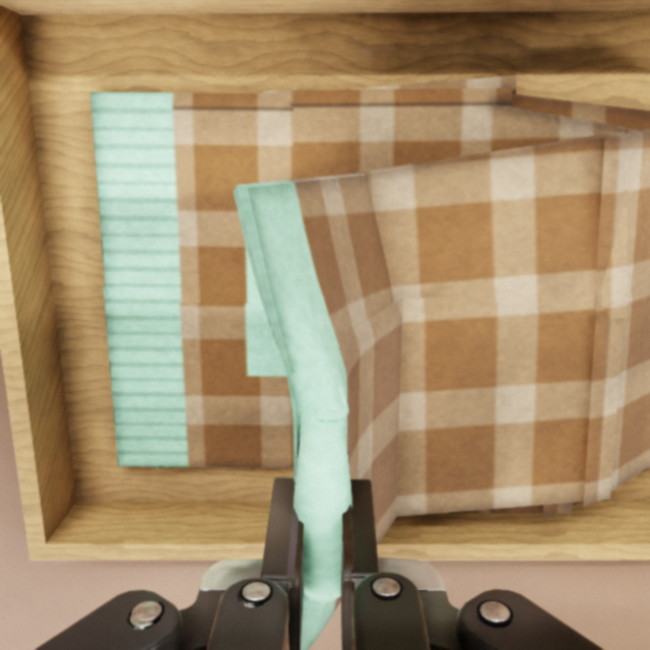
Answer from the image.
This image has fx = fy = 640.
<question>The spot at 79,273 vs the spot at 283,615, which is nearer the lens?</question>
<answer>spot at 283,615</answer>
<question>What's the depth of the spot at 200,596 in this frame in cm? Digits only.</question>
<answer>12.0</answer>
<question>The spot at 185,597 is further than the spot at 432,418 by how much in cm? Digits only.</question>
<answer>9.3</answer>
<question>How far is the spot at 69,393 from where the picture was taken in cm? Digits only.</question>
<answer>29.3</answer>
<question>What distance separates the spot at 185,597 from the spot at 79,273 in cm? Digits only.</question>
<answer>17.1</answer>
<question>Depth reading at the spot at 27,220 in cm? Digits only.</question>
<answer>25.7</answer>
